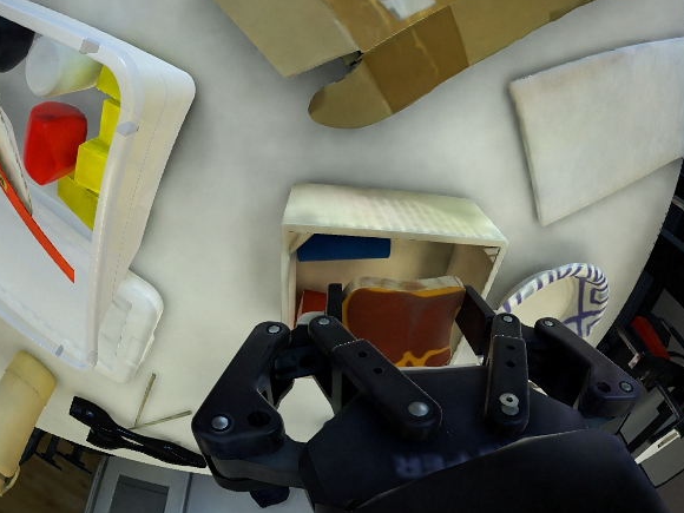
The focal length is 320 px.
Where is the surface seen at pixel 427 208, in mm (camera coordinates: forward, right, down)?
(198, 54, -31)

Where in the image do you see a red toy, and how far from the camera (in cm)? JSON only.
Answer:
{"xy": [58, 155], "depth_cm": 13.8}

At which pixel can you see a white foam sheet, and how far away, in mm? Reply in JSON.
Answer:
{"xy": [571, 114], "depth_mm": 176}

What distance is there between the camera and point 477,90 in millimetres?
180

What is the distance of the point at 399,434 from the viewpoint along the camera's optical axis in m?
0.069

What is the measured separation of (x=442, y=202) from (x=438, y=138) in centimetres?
4.4

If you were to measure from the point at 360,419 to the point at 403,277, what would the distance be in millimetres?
187

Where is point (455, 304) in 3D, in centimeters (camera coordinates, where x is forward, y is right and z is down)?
(15.9, 5.9, 2.5)

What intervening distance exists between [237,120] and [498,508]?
0.219m

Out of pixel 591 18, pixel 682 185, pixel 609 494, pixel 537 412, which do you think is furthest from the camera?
pixel 682 185

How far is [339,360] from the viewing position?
9.6 centimetres

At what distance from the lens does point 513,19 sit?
0.122 m

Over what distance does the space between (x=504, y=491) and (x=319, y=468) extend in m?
0.043

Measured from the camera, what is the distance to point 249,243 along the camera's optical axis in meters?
0.240

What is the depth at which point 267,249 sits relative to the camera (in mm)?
244

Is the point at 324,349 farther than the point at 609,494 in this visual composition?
Yes

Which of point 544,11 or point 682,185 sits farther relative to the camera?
point 682,185

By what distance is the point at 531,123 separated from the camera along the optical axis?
182mm

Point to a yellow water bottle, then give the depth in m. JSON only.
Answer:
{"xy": [22, 389], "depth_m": 0.291}

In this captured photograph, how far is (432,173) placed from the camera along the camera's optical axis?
8.40 inches
